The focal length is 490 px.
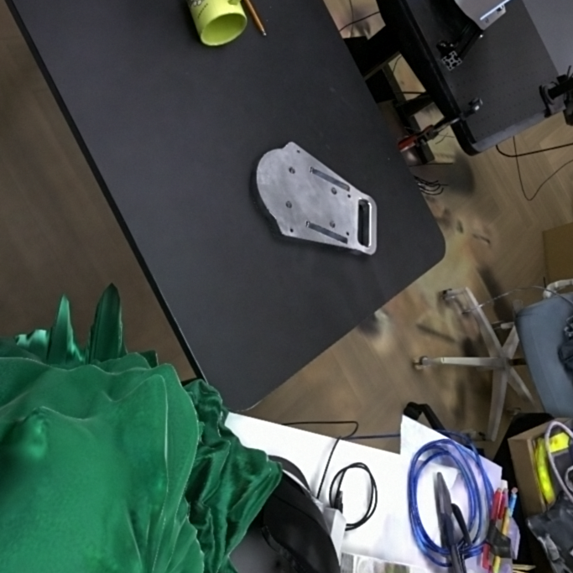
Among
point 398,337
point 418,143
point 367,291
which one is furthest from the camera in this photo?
point 398,337

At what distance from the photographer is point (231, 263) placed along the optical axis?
29.91 inches

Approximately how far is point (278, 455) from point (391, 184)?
61.4 cm

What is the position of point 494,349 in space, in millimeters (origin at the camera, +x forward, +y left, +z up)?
(2214, -877, -262)

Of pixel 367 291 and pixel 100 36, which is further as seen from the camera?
pixel 367 291

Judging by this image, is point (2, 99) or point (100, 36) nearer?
point (100, 36)

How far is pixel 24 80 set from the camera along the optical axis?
1.37 meters

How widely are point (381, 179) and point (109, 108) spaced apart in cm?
58.7

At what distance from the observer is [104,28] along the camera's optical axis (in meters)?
0.71

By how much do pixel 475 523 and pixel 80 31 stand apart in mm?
1113

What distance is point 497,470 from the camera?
108.7 cm

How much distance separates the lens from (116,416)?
473mm

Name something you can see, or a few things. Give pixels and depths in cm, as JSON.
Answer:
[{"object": "silver metal plate", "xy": [298, 190], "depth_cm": 86.0}, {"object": "pliers", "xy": [445, 509], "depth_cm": 93.5}]

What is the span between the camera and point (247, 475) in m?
0.60

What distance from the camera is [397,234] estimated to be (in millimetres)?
1036

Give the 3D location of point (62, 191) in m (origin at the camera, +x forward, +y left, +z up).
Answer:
(1.370, 0.666, 0.283)

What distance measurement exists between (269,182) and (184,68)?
0.790ft

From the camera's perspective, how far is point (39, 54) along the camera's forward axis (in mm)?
637
